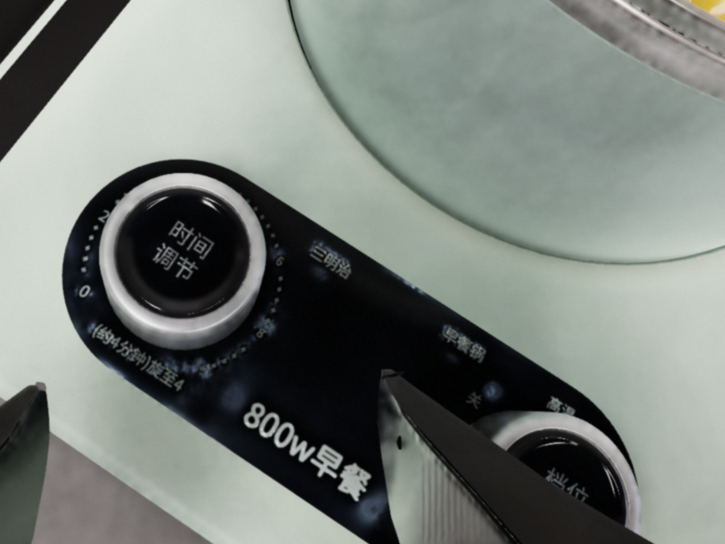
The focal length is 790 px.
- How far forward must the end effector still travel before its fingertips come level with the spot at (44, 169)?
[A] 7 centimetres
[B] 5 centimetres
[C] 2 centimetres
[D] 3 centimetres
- A
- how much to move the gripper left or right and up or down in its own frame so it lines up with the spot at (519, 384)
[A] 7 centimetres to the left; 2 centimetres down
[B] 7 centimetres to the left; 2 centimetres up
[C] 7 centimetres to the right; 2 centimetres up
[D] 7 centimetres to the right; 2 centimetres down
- D
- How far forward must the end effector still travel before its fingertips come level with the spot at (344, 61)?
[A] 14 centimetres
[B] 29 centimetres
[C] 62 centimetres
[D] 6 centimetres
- D
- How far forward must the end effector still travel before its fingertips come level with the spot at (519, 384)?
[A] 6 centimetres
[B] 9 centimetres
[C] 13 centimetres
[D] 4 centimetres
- D
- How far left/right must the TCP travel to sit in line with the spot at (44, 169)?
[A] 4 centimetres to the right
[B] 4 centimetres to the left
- B
